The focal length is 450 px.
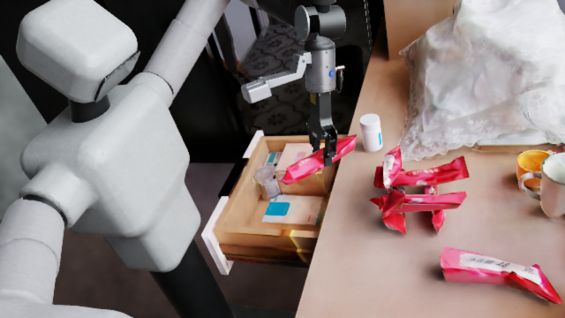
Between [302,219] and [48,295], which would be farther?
[302,219]

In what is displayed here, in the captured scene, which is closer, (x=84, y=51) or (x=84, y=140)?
(x=84, y=51)

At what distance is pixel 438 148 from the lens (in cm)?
100.0

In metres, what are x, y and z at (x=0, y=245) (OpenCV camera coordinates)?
(-0.367, 0.112, 0.579)

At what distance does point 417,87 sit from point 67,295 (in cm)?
199.3

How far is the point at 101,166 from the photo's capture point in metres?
0.750

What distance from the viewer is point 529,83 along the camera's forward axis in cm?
89.3

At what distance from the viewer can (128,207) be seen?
2.659 ft

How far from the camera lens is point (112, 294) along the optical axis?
2.171 meters

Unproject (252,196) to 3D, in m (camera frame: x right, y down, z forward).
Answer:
(-0.080, 0.102, 1.206)

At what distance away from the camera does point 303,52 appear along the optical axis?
798 mm

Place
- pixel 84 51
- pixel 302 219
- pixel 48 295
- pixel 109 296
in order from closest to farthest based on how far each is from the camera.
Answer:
pixel 48 295, pixel 84 51, pixel 302 219, pixel 109 296

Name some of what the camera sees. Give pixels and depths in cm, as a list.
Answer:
- translucent plastic container (271, 189): 120.4 cm
- red snack packet (304, 164): 88.6 cm

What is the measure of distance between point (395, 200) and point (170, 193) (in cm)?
45.6

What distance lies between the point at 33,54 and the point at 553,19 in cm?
99.9

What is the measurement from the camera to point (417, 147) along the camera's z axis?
1028 millimetres

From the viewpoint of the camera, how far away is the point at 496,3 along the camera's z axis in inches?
41.79

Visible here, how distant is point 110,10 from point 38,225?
79.88 inches
